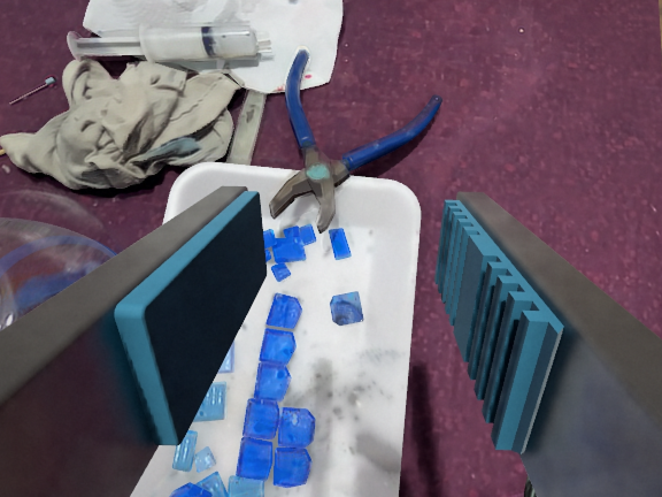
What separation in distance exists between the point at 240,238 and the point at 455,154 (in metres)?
0.218

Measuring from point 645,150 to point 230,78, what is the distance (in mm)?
306

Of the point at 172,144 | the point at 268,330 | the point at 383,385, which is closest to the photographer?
the point at 383,385

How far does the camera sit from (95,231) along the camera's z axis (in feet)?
0.839

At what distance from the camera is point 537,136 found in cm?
24.7

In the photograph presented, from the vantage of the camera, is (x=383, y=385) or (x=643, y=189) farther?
(x=643, y=189)

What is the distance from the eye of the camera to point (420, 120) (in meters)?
0.241

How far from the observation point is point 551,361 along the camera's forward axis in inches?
1.43

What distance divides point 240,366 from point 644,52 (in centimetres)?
36.9

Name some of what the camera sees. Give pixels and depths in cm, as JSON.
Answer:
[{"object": "blue handled pliers", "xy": [315, 163], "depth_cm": 22.1}, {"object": "blue tile", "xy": [266, 382], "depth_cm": 21.7}, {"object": "grey rag", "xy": [152, 105], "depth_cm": 24.4}, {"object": "plastic syringe", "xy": [186, 43], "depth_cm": 25.7}]

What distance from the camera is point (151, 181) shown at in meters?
0.261

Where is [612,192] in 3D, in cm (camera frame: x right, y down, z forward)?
(19.4, -3.8, 23.3)

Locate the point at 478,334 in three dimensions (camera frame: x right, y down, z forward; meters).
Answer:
(0.022, 0.013, 0.052)

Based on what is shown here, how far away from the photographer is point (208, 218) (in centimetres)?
6.3

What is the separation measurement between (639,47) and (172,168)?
1.182 feet

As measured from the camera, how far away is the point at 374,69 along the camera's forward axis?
26.9cm

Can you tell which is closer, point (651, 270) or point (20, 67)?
point (651, 270)

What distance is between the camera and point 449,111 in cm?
25.6
